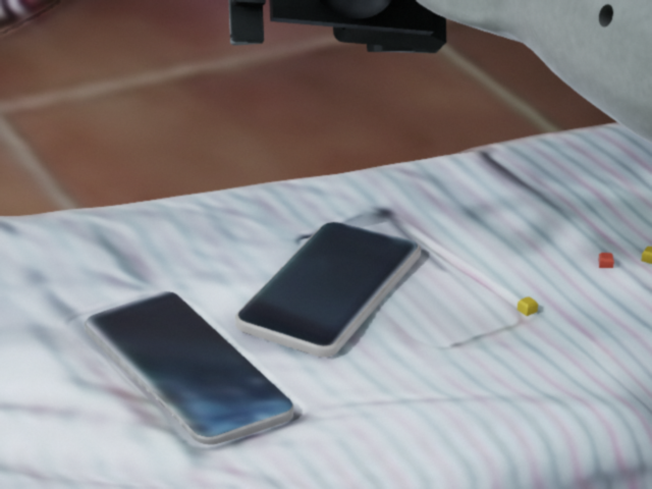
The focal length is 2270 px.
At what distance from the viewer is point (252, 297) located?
152.2 cm

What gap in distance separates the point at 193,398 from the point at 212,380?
2.4cm

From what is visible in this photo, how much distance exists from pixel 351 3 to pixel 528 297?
0.295 meters

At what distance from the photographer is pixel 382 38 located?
1.388 metres

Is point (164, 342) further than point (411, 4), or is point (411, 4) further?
point (164, 342)

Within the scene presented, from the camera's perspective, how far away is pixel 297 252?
157.5 centimetres

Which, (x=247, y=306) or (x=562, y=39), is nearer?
(x=562, y=39)

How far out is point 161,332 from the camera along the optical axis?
1479 mm

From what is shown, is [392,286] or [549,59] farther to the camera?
[392,286]

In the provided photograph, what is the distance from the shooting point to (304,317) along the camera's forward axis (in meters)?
1.504

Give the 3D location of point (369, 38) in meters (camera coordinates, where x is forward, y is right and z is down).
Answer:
(1.386, 0.026, -0.126)

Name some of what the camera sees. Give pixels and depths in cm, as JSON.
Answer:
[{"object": "phone", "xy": [341, 302], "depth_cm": 152.3}]

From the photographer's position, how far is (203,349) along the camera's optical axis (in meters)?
1.464

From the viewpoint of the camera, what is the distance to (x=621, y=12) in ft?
3.312

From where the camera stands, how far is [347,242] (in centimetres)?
159.0

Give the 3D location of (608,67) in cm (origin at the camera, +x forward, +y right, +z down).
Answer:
(102.0, 12.7, -7.9)

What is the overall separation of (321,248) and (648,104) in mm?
600

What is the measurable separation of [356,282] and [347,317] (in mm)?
44
